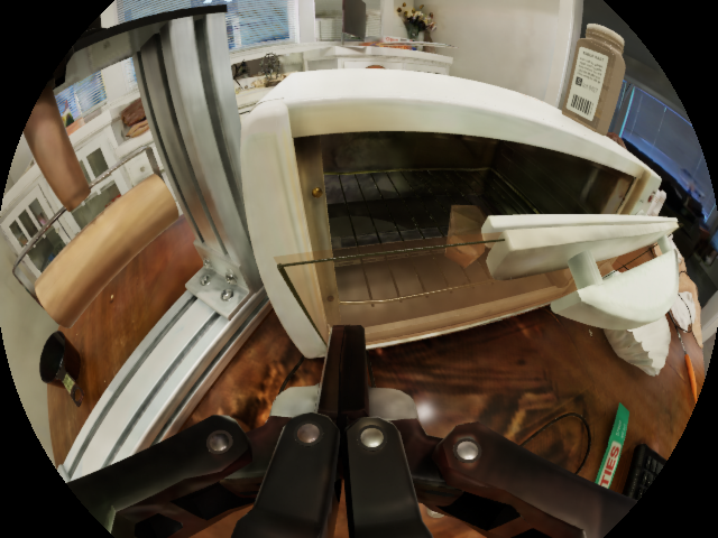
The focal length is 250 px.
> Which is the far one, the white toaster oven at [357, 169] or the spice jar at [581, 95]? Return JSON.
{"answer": "white toaster oven"}
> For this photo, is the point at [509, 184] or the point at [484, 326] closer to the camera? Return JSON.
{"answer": "point at [484, 326]"}
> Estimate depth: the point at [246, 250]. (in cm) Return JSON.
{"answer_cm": 18.7}
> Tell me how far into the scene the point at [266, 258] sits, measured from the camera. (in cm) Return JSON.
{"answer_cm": 10.4}
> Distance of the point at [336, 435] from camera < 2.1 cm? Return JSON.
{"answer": false}
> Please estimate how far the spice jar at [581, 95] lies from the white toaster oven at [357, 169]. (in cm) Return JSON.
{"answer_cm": 27.5}
